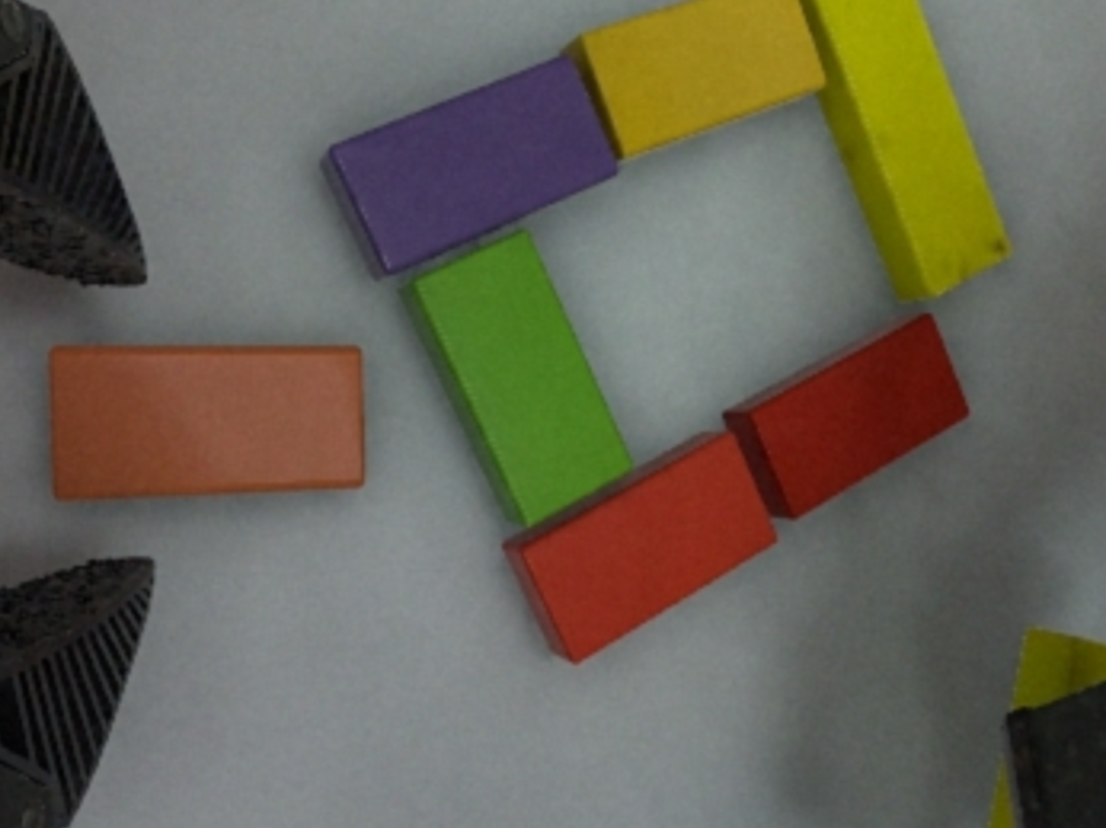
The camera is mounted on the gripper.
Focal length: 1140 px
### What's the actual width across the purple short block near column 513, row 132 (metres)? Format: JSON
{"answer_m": 0.030}

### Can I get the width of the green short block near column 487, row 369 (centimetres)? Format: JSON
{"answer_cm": 3.2}

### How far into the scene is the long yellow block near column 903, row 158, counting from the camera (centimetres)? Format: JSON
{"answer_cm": 28.9}

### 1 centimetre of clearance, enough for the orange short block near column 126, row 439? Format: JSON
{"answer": false}

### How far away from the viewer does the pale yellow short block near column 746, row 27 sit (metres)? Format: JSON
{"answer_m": 0.273}

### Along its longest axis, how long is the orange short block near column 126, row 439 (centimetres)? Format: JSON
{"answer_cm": 6.0}

